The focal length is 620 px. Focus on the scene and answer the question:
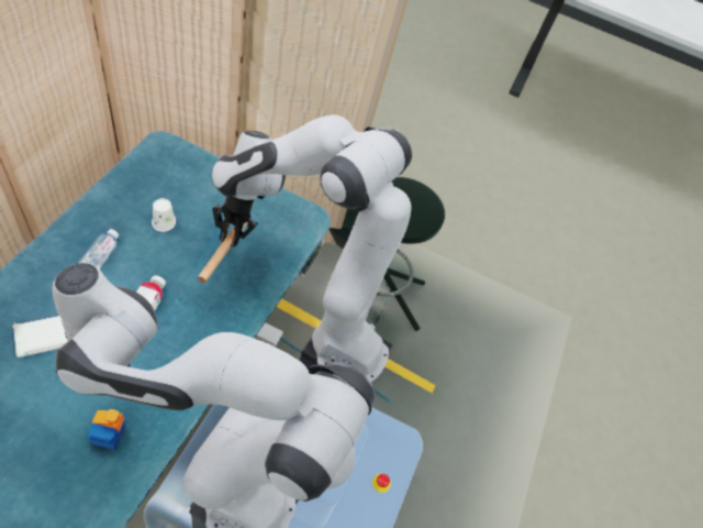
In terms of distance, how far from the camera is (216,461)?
1119 millimetres

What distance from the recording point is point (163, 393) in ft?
3.02

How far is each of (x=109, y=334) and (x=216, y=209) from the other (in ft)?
2.50

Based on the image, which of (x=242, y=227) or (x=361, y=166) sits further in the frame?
(x=242, y=227)

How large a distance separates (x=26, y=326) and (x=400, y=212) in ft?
3.52

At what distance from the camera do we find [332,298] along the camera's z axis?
141.3 centimetres

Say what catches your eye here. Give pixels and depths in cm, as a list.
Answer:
- clear plastic water bottle [108, 240]: 178.5 cm
- orange block [104, 419]: 146.6 cm
- wooden rolling stick [221, 253]: 172.2 cm

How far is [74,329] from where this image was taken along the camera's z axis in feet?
3.54

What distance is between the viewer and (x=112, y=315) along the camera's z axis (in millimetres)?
1020

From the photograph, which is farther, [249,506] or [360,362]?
[360,362]

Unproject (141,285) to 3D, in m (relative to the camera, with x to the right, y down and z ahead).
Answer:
(-0.586, 0.060, 1.716)

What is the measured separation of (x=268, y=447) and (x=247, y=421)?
140 mm

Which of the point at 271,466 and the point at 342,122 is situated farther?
the point at 342,122

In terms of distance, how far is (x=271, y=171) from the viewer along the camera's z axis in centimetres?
138.3

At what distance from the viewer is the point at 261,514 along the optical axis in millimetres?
1380

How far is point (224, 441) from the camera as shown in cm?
114.8

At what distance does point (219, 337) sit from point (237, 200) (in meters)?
0.76

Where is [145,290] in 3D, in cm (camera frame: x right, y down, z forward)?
(-57.0, 7.4, 170.6)
